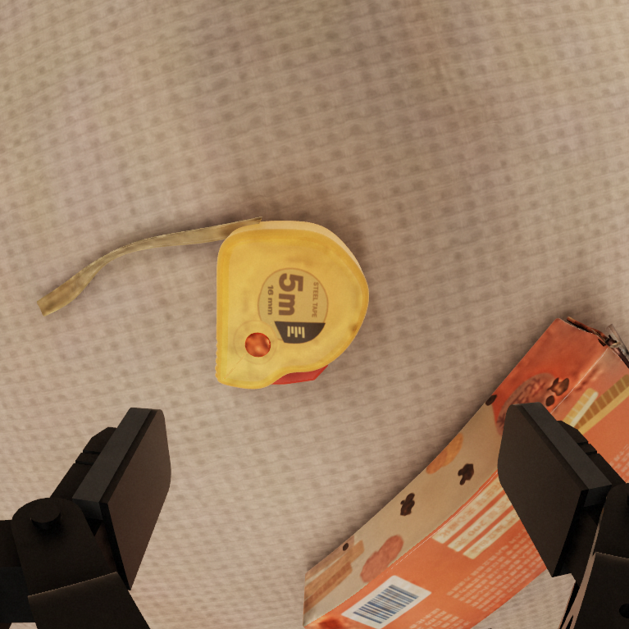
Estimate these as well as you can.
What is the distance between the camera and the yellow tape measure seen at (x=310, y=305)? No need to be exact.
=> 8 in
